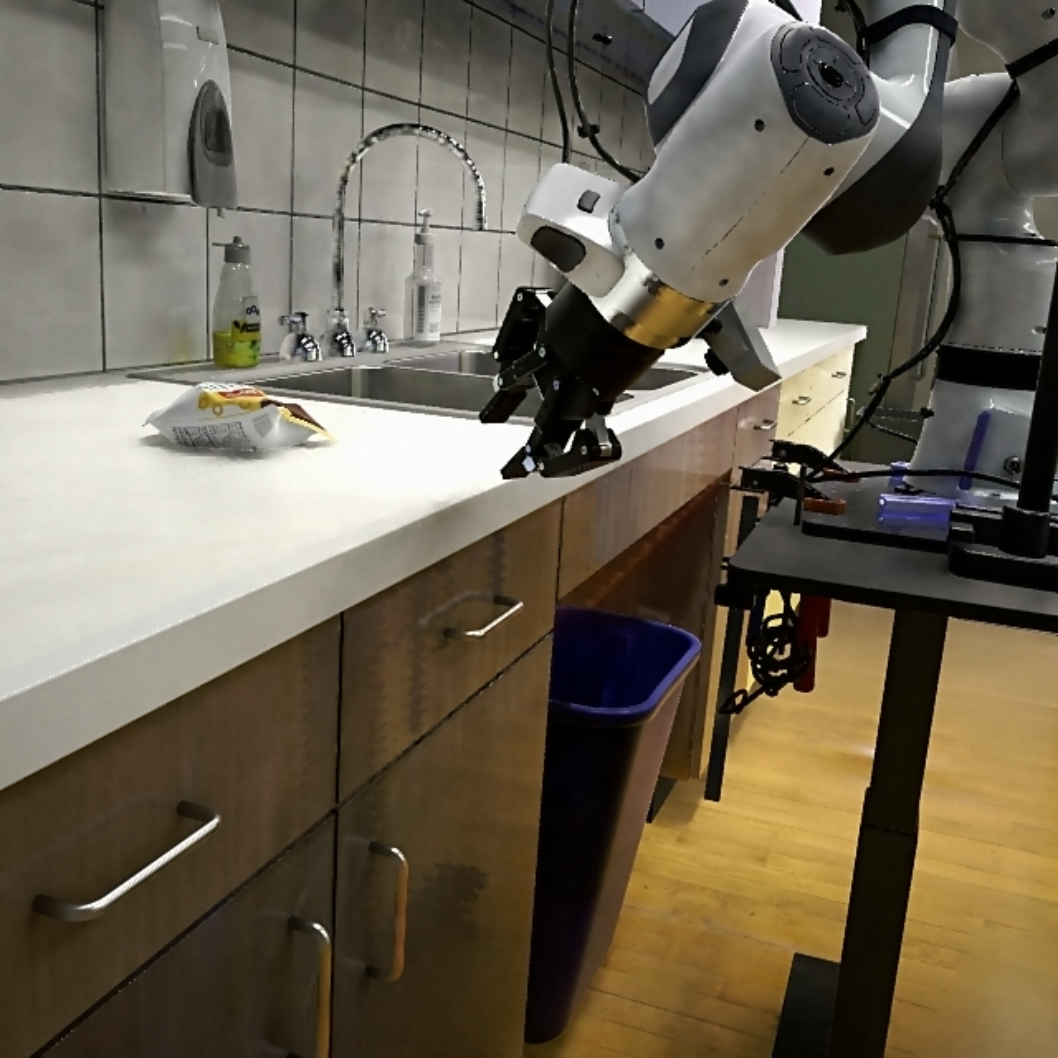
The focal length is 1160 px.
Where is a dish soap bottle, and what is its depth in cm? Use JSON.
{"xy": [230, 324], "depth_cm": 145.0}
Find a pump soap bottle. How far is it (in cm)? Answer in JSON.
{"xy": [427, 314], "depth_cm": 192.8}
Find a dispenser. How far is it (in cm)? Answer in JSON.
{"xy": [207, 131], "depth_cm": 132.1}
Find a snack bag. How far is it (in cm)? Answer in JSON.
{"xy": [255, 428], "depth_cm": 93.0}
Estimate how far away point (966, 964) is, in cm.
180.8
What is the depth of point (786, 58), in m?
0.573
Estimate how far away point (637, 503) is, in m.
1.425
